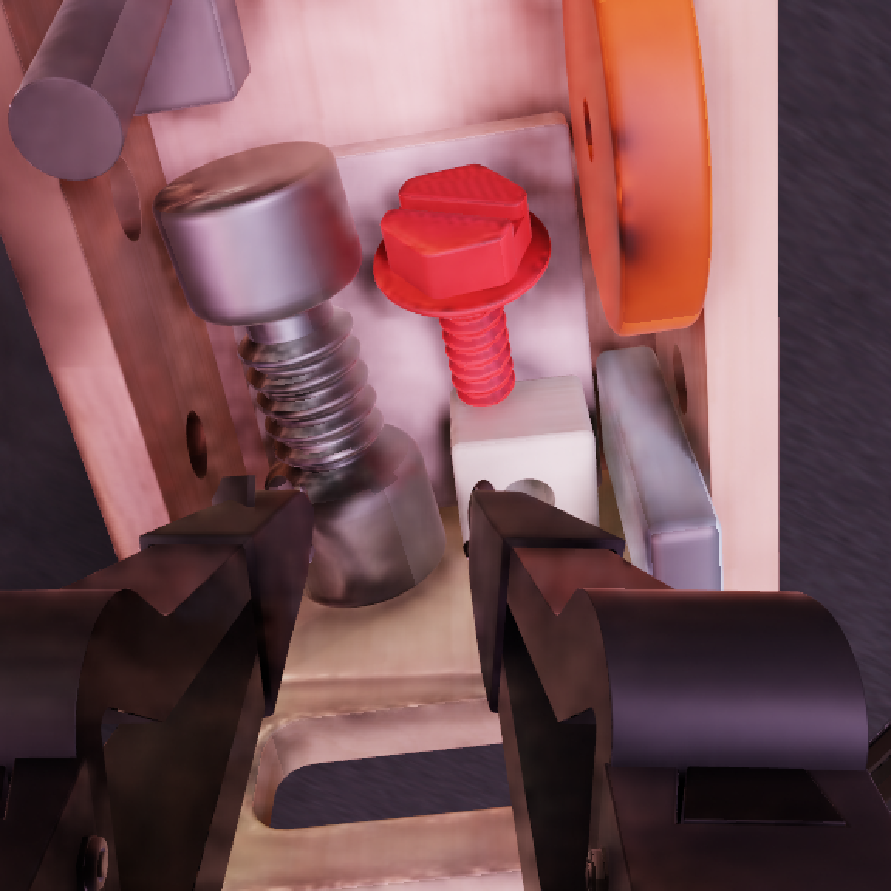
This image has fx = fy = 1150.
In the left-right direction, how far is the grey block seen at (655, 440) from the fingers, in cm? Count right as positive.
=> 4.9
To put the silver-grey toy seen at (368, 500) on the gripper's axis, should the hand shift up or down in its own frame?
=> down
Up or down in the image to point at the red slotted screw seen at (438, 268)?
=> up
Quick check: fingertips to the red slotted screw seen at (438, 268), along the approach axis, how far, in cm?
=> 5.4
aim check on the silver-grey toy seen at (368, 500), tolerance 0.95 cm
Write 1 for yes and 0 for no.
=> 0
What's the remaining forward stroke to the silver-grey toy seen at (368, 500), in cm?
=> 6.4
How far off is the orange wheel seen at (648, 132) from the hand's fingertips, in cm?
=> 6.7
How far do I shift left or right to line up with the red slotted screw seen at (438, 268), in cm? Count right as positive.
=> 0.7
